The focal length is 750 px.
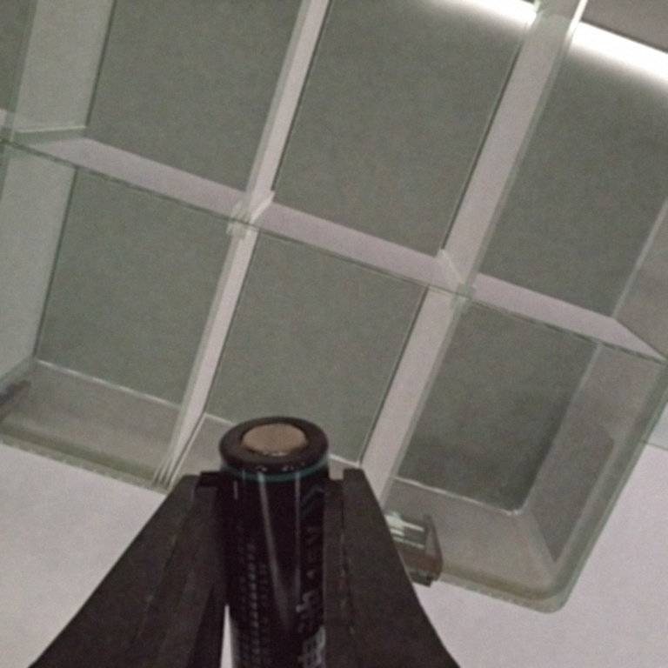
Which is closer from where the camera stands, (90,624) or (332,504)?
(90,624)

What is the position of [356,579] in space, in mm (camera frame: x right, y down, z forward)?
(2, 24, 73)

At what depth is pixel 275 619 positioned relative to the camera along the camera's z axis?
9.5cm

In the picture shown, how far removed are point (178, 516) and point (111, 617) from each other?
1.9 cm

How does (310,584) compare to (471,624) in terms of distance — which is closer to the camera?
(310,584)

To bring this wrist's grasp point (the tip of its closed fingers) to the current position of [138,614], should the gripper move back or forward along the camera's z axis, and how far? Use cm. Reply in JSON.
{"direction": "back", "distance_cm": 3.2}

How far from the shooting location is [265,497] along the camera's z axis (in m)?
0.09

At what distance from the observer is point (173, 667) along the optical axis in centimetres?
6.9

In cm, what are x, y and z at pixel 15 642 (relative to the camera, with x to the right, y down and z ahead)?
(-9.9, 9.5, 23.2)

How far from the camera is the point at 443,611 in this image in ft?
0.73

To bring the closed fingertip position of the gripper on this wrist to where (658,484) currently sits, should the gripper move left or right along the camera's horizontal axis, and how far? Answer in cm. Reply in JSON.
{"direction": "right", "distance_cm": 9.9}

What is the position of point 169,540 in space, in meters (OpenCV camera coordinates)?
(-0.018, 0.023, 0.082)

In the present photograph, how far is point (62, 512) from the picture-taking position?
218mm

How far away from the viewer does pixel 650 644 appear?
224 millimetres

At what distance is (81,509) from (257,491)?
0.15 m

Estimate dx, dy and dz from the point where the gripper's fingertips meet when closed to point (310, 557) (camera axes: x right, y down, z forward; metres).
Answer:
(0.005, 0.005, -0.007)

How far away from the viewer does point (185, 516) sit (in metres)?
0.09

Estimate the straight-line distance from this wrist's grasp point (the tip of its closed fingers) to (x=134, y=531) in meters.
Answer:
0.13

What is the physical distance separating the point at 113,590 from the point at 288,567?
0.084ft

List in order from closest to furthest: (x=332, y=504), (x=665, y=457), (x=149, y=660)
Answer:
(x=149, y=660) → (x=332, y=504) → (x=665, y=457)

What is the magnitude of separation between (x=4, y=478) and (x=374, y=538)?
0.552ft

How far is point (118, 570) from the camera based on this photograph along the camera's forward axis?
0.249 ft

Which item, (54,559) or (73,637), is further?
(54,559)

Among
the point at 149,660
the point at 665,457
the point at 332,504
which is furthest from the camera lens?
the point at 665,457

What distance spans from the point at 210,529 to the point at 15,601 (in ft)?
0.56

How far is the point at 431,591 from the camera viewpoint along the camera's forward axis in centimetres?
22.1
